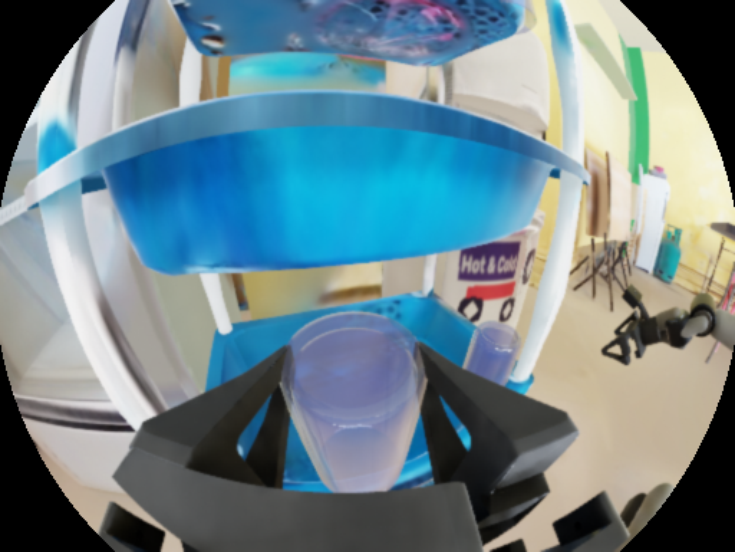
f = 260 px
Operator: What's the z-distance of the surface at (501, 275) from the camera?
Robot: 19.1 in or so.
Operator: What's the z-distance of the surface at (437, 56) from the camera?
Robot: 10.0 in or so.
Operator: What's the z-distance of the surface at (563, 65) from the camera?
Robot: 5.2 in or so.
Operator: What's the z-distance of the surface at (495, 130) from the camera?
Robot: 2.9 in or so.
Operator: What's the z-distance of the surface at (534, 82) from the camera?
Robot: 13.2 in or so.
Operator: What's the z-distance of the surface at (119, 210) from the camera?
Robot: 3.3 in or so.
